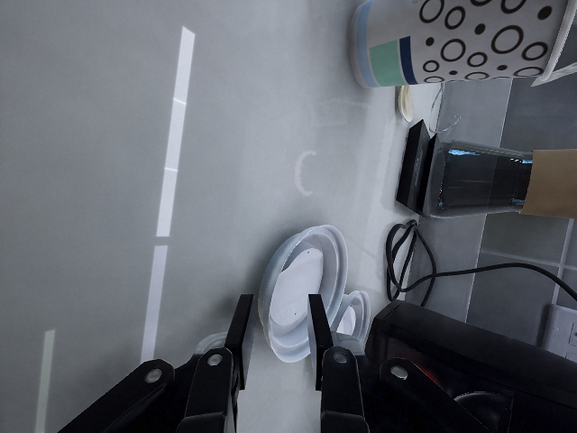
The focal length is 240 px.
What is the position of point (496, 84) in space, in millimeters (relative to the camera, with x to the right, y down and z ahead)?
(367, -234, 418)

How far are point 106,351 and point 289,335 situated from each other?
0.379ft

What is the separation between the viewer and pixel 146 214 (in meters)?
0.090

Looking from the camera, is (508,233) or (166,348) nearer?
(166,348)

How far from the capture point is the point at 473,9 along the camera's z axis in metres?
0.127

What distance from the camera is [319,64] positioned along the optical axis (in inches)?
6.16

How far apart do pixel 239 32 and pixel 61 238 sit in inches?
4.27

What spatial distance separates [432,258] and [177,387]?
0.472m

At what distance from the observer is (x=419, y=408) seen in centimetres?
6.6

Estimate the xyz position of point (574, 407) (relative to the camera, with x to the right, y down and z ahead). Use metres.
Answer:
(0.278, 0.185, 0.230)

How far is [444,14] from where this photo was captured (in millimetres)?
136

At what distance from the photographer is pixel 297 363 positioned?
0.194 meters

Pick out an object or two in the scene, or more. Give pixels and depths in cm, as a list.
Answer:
- spoon (404,108): 29.0 cm
- black coffee grinder (552,411): 23.2 cm
- black scale (409,195): 31.9 cm
- black power cord (570,291): 29.6 cm
- glass coffee maker (529,188): 30.5 cm

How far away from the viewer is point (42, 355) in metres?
0.073

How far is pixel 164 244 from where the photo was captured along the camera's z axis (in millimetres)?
97

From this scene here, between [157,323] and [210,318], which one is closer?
[157,323]

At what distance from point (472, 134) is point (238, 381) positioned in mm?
540

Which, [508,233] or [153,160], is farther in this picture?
[508,233]
